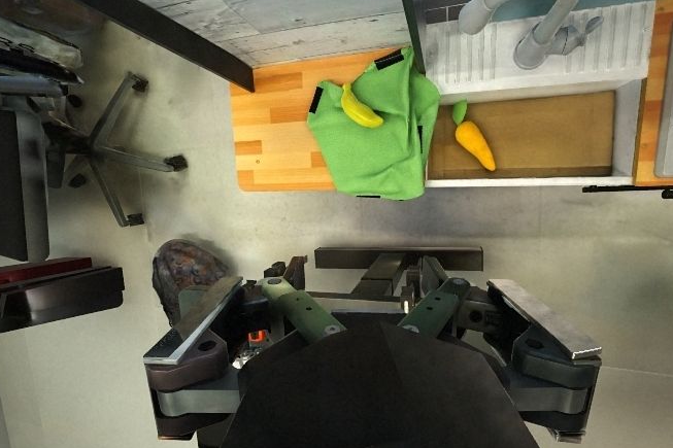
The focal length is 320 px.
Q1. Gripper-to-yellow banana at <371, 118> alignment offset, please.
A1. Shift 2.4 cm right and 11.8 cm up.

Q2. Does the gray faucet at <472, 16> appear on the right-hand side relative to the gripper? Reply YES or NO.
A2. YES

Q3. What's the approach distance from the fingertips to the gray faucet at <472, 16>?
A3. Still 25.3 cm.

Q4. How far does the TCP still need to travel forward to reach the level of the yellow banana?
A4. Roughly 39.9 cm.

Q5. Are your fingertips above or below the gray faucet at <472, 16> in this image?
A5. In the image, the fingertips are below the gray faucet at <472, 16>.

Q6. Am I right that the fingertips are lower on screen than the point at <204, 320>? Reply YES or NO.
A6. NO.

